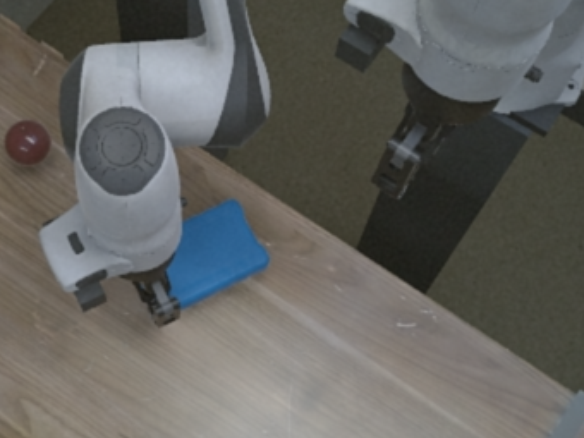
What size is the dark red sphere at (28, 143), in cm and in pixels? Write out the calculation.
Physical span ~ 5.4 cm
Edges: (3, 143), (51, 143)
Span in pixels = 51 - 3 = 48 px
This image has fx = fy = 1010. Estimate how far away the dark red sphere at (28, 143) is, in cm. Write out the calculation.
Distance from the camera = focal length * physical span / span in pixels = 1010 * 5.4 / 48 = 113.6 cm
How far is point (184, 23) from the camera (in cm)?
150.7
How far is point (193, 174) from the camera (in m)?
1.181
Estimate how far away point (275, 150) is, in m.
2.162
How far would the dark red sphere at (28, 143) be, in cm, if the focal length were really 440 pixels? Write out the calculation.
Distance from the camera = focal length * physical span / span in pixels = 440 * 5.4 / 48 = 49.5 cm
